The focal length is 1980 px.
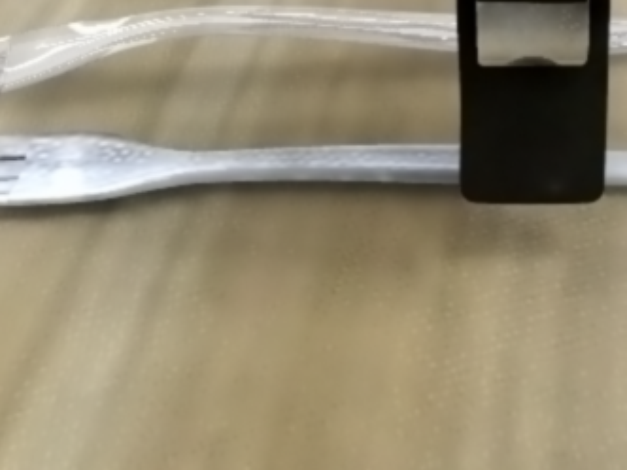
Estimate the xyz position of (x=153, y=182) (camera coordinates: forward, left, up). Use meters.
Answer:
(0.340, 0.027, 0.009)

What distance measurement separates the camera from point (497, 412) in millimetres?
282

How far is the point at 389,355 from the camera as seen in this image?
29.5 centimetres

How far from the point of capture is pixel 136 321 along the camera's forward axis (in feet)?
1.004

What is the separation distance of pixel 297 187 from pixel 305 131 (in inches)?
0.87

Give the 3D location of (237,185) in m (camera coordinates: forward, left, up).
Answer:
(0.344, 0.013, 0.008)

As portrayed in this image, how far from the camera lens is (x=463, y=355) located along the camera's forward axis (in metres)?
0.295

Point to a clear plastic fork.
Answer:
(320, 21)

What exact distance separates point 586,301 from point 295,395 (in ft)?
0.163

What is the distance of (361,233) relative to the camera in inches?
12.91

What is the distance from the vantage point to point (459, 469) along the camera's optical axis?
0.887 feet

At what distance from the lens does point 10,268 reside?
322mm

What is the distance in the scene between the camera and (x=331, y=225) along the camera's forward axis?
1.084 feet
